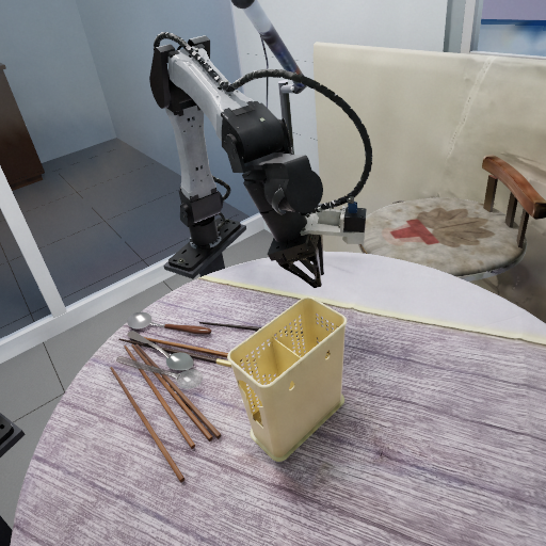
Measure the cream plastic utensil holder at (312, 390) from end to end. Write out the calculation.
Physical size ≈ 17.8 cm
Edges: (247, 415), (346, 321)
Size in pixels = √((346 − 247)² + (415 − 321)²) = 137 px
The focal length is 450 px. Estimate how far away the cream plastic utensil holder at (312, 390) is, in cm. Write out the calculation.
Distance = focal length × physical size ÷ size in pixels = 450 × 17.8 ÷ 137 = 58.5 cm
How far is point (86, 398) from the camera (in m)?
0.720
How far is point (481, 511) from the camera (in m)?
0.504
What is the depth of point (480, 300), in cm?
77.4
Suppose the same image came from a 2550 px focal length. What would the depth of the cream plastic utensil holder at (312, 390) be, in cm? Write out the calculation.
Distance = focal length × physical size ÷ size in pixels = 2550 × 17.8 ÷ 137 = 331.3 cm
